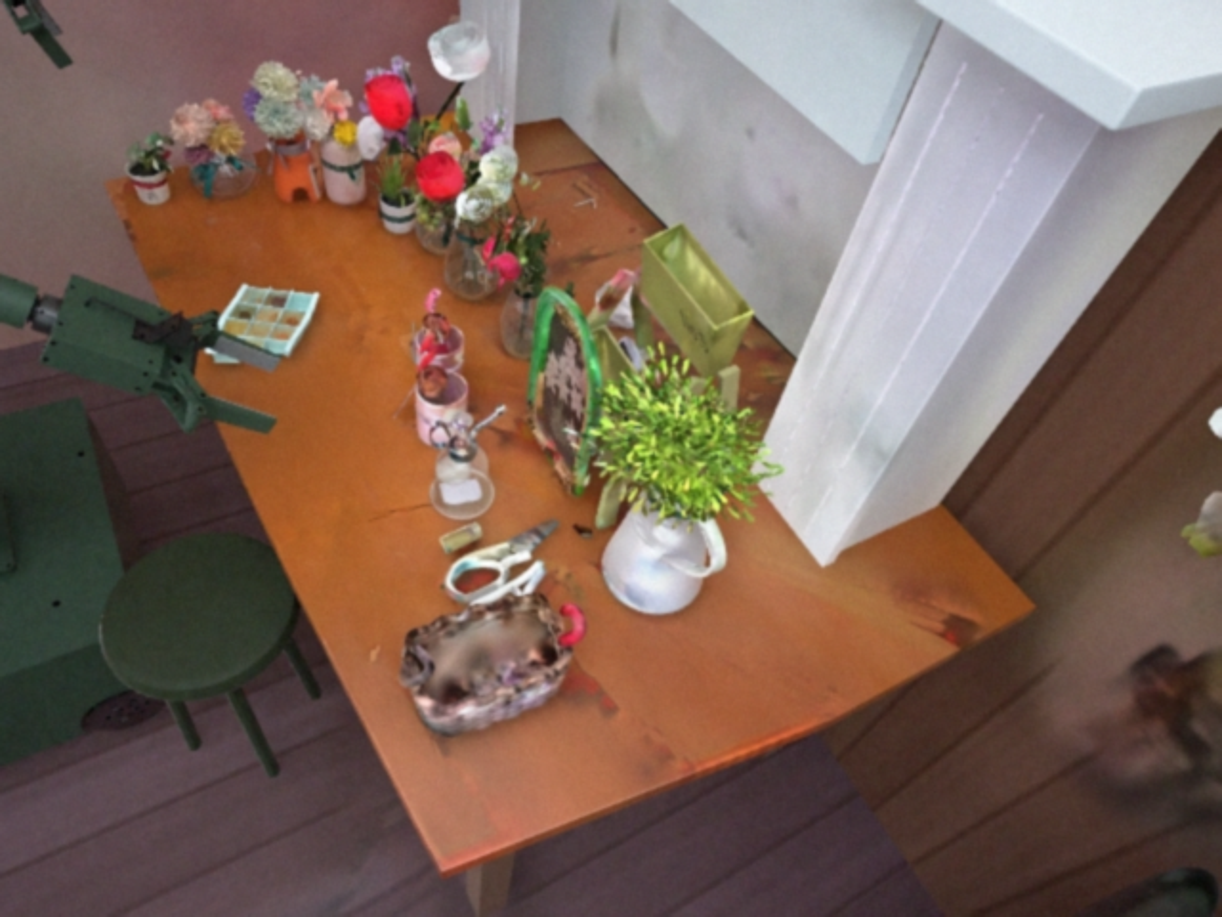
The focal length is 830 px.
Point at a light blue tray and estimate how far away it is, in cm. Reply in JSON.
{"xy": [306, 304], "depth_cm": 120.1}
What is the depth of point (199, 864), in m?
1.386
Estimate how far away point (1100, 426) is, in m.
0.940
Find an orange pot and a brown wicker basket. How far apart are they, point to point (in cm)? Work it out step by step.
Orange pot: at (298, 170), depth ~ 131.4 cm
Brown wicker basket: at (466, 694), depth ~ 82.2 cm
Offset across the image ~ 77.6 cm
Depth offset = 131.4 - 82.2 = 49.2 cm
Straight-line distance = sqrt(offset across the image**2 + depth offset**2) = sqrt(77.6**2 + 49.2**2) = 91.9 cm
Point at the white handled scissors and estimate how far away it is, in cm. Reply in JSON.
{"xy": [459, 566], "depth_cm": 95.3}
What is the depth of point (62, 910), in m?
1.320
